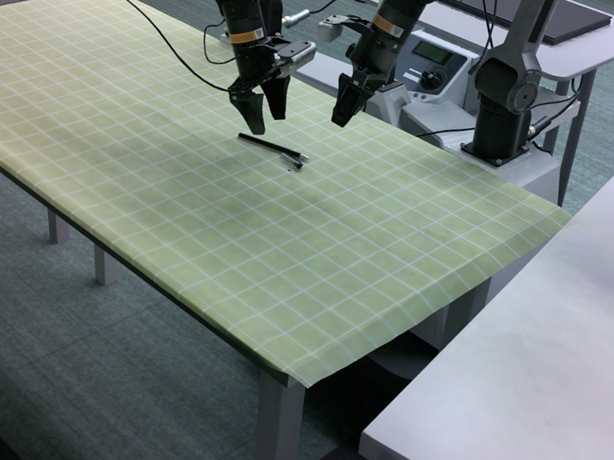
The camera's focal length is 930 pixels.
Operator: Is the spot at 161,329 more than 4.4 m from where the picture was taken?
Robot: No
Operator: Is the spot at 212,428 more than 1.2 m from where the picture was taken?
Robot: Yes
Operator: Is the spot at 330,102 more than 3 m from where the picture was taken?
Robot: No
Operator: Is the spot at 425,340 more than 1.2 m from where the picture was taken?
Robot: Yes
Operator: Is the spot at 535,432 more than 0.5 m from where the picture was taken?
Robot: Yes
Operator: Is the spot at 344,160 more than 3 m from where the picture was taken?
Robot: No
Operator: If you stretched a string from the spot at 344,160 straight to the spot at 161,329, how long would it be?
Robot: It's about 0.94 m.
